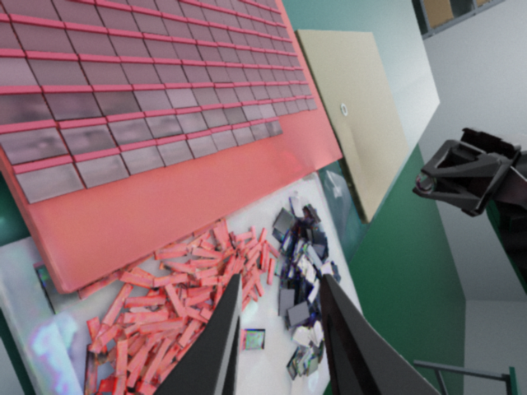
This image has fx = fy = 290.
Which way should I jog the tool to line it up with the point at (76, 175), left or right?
left
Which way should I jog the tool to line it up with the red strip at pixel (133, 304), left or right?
left
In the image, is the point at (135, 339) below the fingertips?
yes
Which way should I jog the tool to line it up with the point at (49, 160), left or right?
left
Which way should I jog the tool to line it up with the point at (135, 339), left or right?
left
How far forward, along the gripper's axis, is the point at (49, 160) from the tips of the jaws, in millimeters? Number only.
76
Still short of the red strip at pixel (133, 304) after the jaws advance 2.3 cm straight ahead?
yes
